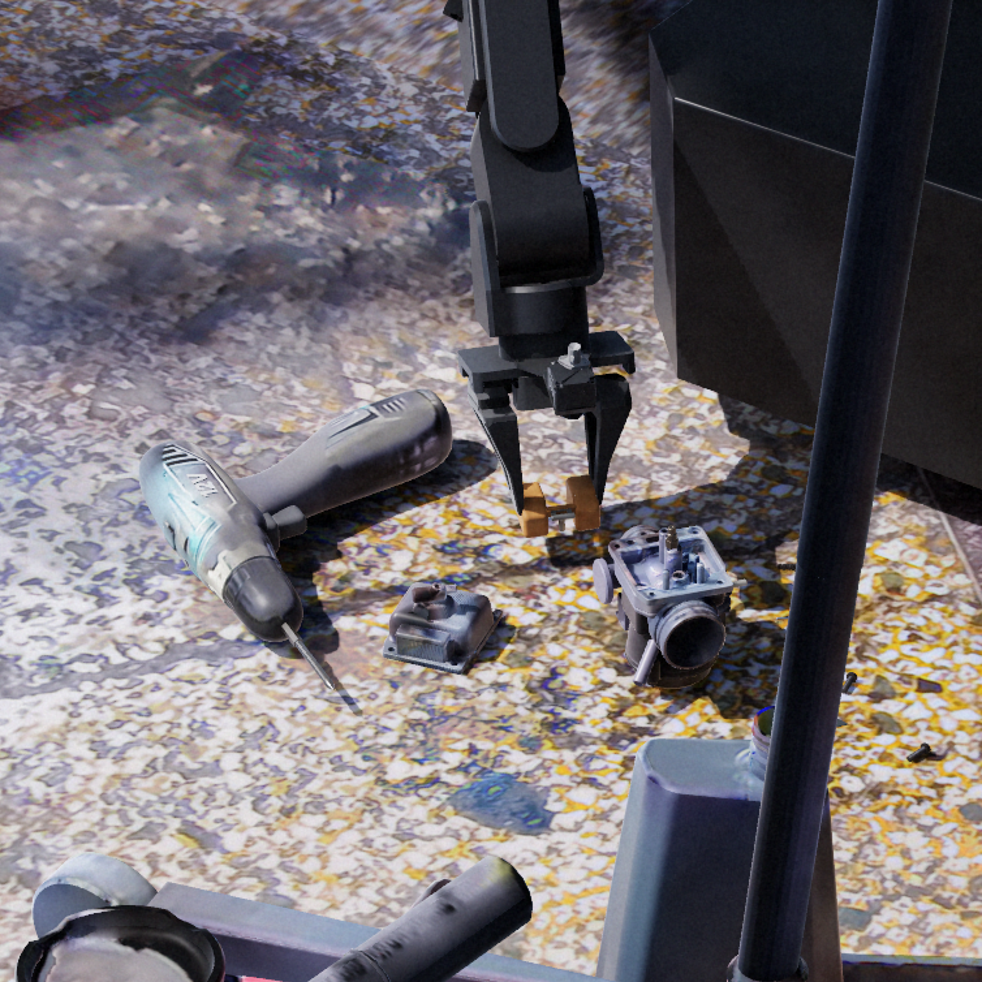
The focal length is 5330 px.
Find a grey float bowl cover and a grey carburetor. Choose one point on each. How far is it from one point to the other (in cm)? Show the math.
Grey float bowl cover: pixel (444, 631), depth ≈ 326.1 cm
Grey carburetor: pixel (693, 593), depth ≈ 318.2 cm
Offset in the image plane ≈ 14.8 cm
Depth offset = 326.1 - 318.2 = 7.9 cm
Straight-line distance = √(offset in the image plane² + depth offset²) = √(14.8² + 7.9²) = 16.8 cm
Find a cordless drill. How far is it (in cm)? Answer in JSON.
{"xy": [254, 516], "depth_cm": 333.0}
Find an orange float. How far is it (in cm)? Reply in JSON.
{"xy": [580, 500], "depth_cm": 333.1}
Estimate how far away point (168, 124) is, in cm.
380.3
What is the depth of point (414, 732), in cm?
321.4
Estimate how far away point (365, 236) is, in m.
3.677
